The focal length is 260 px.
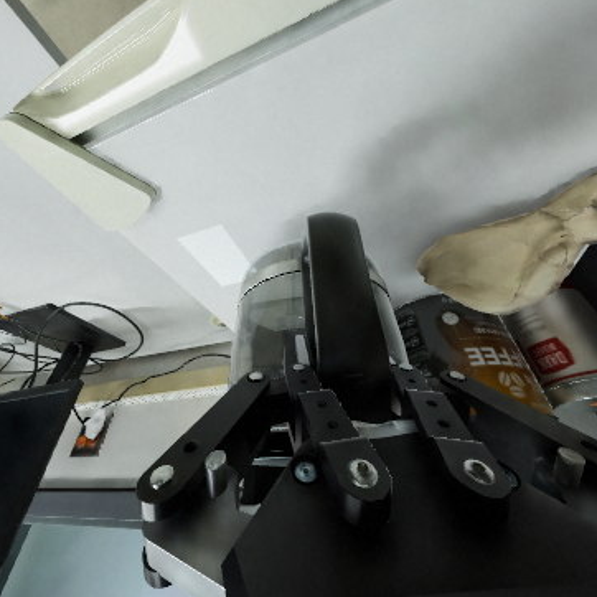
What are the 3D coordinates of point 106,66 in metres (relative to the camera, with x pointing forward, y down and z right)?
(0.169, -0.175, -0.146)

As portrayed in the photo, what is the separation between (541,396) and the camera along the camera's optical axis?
0.322 meters

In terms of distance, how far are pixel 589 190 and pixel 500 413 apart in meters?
0.243

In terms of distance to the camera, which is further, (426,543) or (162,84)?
(162,84)

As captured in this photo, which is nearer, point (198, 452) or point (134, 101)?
point (198, 452)

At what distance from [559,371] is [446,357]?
0.360ft

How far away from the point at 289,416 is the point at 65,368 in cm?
88.8

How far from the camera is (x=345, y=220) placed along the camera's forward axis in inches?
6.03

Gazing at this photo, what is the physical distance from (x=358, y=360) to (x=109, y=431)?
3.255 ft

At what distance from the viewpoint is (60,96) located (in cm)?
18.0

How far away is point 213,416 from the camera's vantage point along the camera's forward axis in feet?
0.297

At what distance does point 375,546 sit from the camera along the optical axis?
5.9 cm

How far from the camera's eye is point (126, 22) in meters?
0.146

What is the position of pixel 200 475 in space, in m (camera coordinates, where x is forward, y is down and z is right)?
(0.073, 0.045, -0.027)

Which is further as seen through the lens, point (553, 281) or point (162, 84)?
point (553, 281)

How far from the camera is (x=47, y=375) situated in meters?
1.036

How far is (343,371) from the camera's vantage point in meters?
0.109
